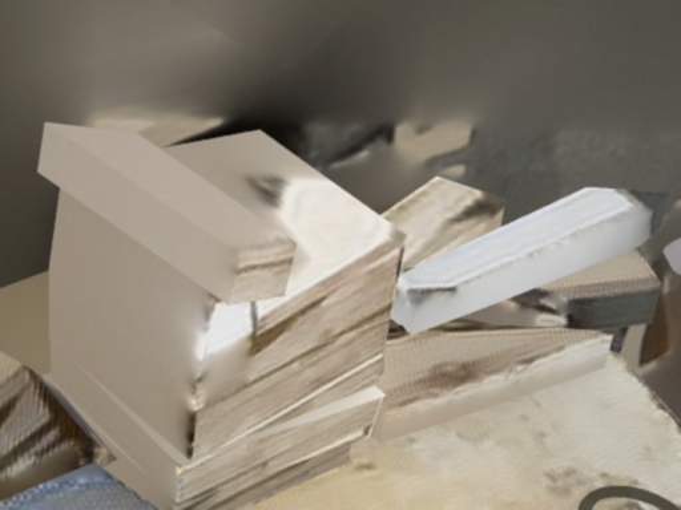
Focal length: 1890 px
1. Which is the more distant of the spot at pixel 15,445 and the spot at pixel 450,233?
spot at pixel 450,233
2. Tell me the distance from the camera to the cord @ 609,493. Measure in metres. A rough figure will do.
1.4
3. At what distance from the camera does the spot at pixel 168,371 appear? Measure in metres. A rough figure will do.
1.2
